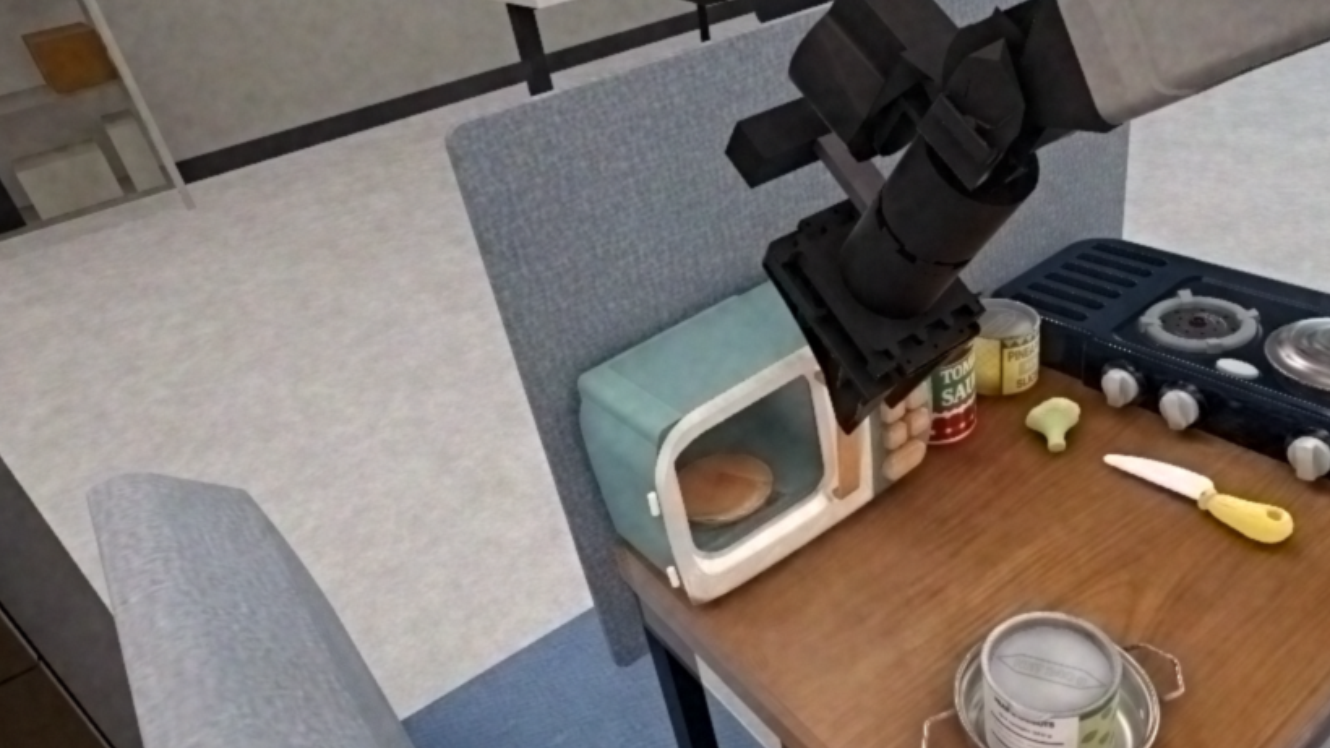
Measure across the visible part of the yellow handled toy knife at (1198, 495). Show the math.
Physical span ≈ 13.2 cm
Edges: (1104, 456), (1290, 533)
Span in pixels = √((1290 − 1104)² + (533 − 456)²) = 201 px
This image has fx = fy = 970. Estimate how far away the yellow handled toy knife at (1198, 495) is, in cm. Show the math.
Depth = focal length × physical span ÷ span in pixels = 970 × 13.2 ÷ 201 = 63.7 cm
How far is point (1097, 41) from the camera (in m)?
0.332
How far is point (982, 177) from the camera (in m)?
0.386
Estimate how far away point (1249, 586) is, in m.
0.578
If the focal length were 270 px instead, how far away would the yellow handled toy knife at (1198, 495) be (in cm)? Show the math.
Depth = focal length × physical span ÷ span in pixels = 270 × 13.2 ÷ 201 = 17.7 cm
